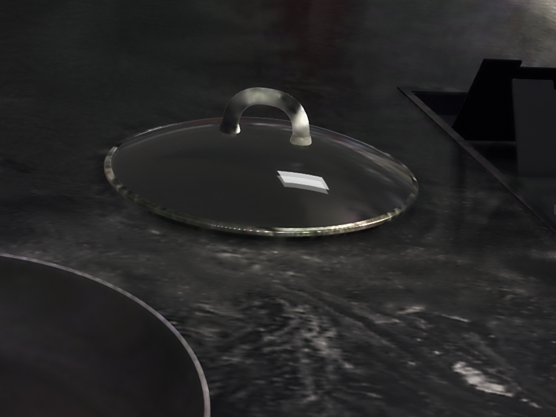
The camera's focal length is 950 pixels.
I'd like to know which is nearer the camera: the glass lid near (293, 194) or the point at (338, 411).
The point at (338, 411)
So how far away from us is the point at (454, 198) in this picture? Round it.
Approximately 0.73 meters
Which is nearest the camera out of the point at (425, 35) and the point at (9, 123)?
The point at (9, 123)
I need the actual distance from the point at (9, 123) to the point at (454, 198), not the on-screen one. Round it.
Approximately 0.38 meters
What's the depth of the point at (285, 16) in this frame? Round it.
Approximately 1.33 meters
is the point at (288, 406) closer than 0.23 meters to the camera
Nope
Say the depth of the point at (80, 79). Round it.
Approximately 0.95 meters
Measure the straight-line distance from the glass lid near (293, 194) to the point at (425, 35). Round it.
Approximately 0.71 meters
